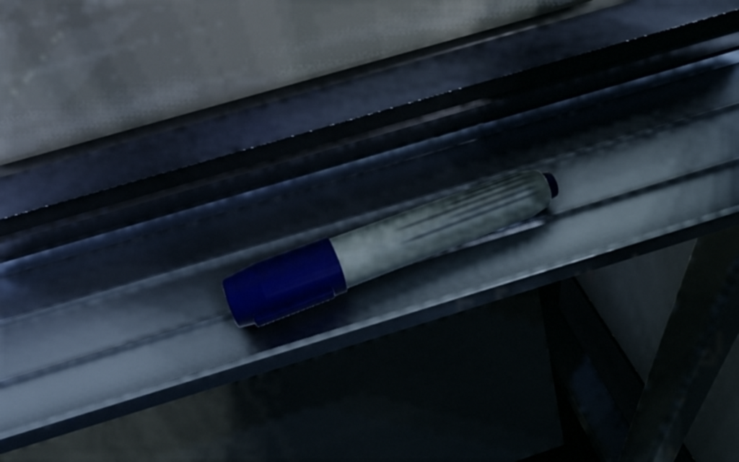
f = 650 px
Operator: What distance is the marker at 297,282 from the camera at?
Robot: approx. 214 mm
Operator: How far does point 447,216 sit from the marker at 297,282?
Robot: approx. 56 mm
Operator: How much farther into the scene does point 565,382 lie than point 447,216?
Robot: approx. 617 mm
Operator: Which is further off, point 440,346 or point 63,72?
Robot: point 440,346
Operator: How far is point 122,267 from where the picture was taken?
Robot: approx. 256 mm
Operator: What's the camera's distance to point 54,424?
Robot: approx. 203 mm
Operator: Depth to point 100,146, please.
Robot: approx. 236 mm
